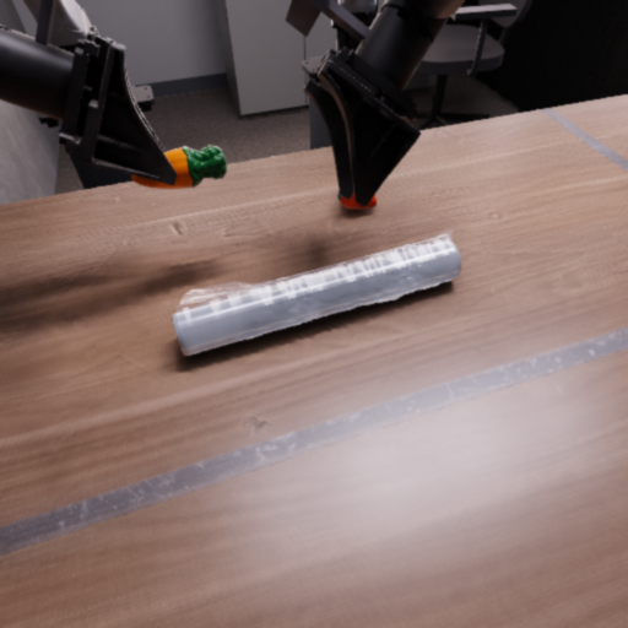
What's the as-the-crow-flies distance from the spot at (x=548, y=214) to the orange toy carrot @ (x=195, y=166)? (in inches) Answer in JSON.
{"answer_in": 17.6}
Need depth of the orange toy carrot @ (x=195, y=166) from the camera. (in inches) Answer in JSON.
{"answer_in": 18.0}
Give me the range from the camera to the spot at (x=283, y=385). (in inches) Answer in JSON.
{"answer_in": 17.2}
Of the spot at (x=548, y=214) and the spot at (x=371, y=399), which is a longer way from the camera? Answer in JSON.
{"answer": "spot at (x=548, y=214)"}
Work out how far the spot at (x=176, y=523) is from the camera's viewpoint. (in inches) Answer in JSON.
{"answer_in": 14.0}
